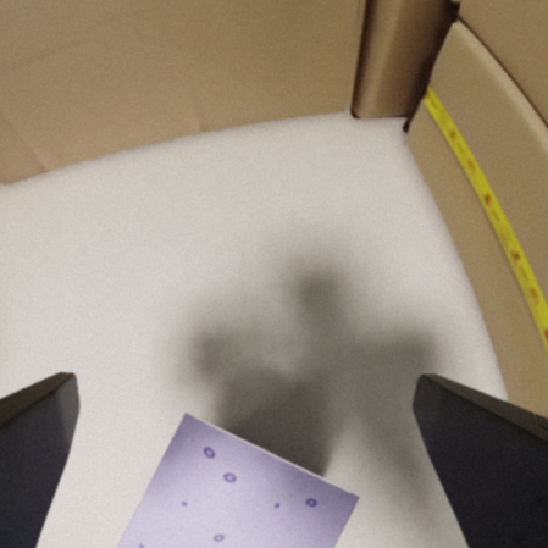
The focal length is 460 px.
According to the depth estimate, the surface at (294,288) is 363 millimeters from the camera.
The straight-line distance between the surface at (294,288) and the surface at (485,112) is 196 millimeters.
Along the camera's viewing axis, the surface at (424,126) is 371 millimeters out.
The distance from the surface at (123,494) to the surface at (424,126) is 384 millimeters.
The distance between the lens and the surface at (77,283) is 367 millimeters.
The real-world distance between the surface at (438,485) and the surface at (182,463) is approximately 220 millimeters.
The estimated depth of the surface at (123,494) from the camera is 302 millimeters.
